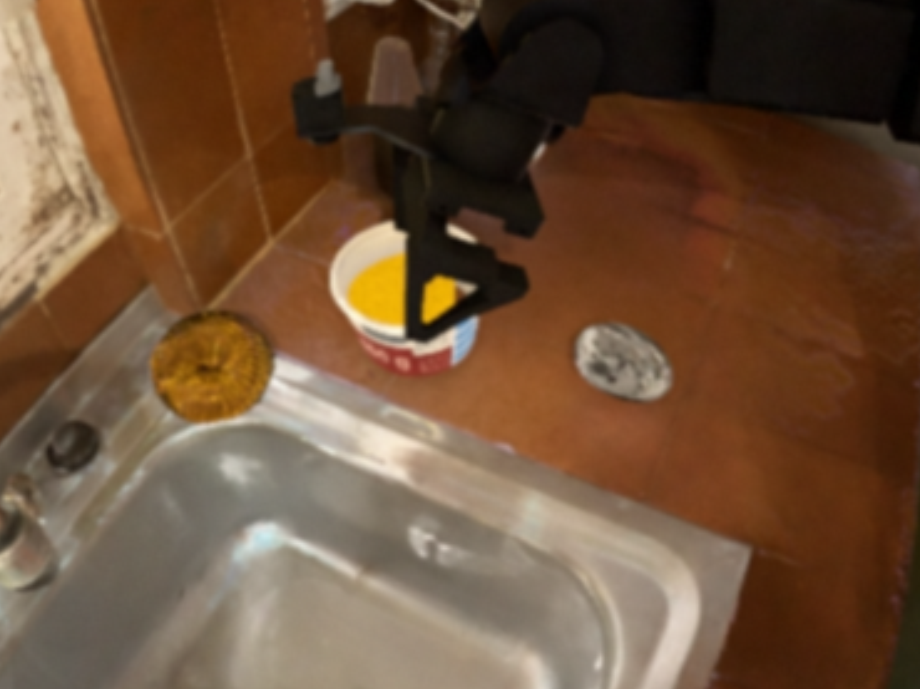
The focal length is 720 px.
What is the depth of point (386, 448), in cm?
50.9
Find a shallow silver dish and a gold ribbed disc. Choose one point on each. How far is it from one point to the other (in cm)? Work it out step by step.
Shallow silver dish: at (635, 356), depth: about 52.3 cm
Gold ribbed disc: at (210, 381), depth: about 50.9 cm
Difference in the image plane: about 31.5 cm
Depth difference = 52.3 - 50.9 = 1.4 cm
Straight-line distance = sqrt(difference in the image plane^2 + depth difference^2) = sqrt(31.5^2 + 1.4^2) = 31.5 cm
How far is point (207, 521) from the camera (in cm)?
59.0
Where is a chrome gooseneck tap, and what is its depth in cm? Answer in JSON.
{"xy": [6, 538], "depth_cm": 25.2}
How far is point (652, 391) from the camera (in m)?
0.497
